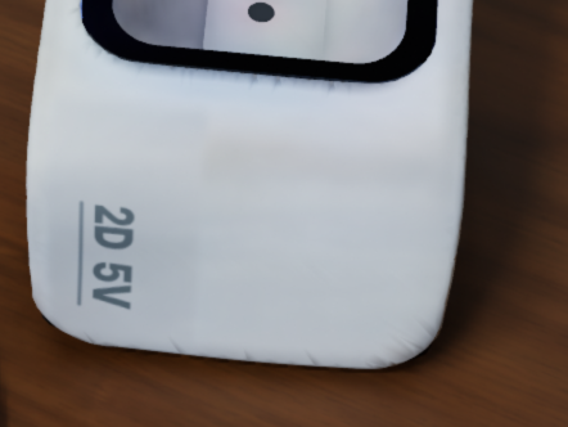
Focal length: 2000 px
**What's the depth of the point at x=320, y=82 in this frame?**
408 millimetres

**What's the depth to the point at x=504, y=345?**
445 millimetres

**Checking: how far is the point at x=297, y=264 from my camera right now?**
412 millimetres

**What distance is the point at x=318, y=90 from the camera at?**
407 millimetres

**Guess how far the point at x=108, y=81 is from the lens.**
407 millimetres

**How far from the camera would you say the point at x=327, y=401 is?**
430 millimetres

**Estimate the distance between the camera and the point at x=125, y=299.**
423 millimetres

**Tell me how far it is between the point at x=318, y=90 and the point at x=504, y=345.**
78 millimetres

